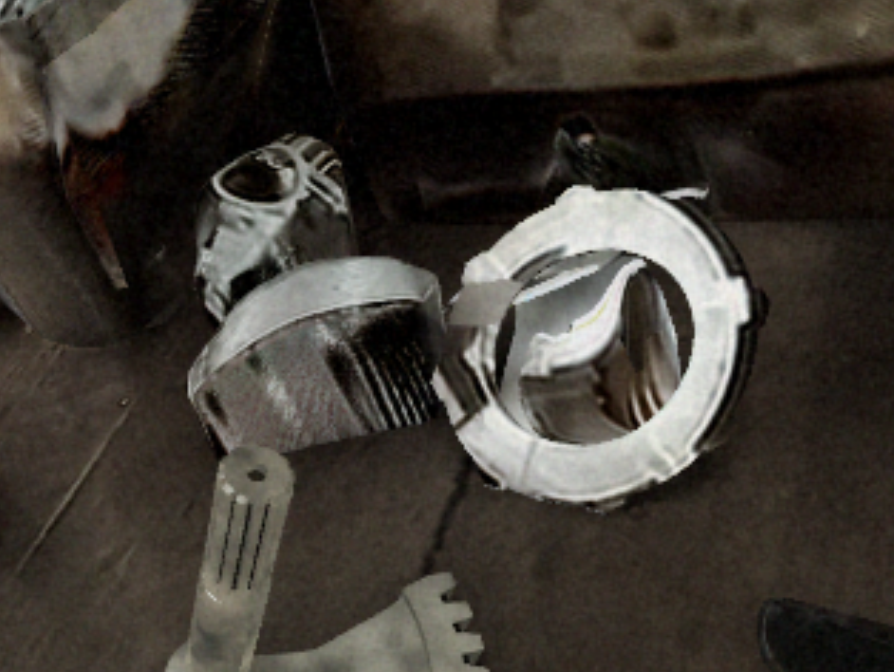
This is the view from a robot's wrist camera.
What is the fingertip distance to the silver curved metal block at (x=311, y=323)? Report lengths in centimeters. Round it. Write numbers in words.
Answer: twenty-three centimetres
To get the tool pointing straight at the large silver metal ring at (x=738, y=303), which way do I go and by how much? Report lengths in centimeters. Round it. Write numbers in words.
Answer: twelve centimetres right, two centimetres up
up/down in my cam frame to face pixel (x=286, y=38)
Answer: up
